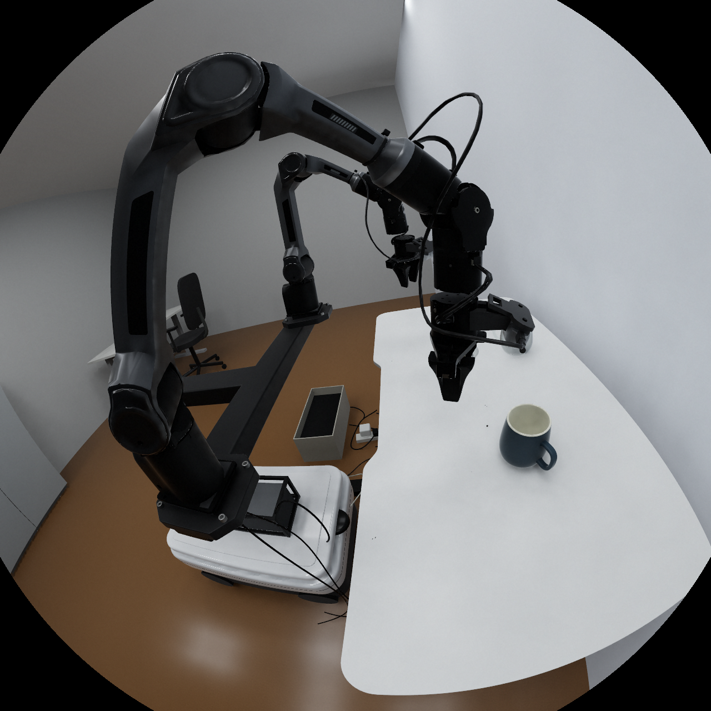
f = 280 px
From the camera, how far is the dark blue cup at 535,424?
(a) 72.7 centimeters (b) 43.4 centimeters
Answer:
(b) 43.4 centimeters
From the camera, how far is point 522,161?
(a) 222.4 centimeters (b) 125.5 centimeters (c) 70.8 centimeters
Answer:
(c) 70.8 centimeters
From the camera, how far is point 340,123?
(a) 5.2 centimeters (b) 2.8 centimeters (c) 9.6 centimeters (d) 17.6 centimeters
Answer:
(d) 17.6 centimeters
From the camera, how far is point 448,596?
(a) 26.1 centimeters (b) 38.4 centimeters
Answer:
(a) 26.1 centimeters
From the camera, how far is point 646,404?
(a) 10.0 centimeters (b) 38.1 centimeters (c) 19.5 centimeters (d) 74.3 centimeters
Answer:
(b) 38.1 centimeters
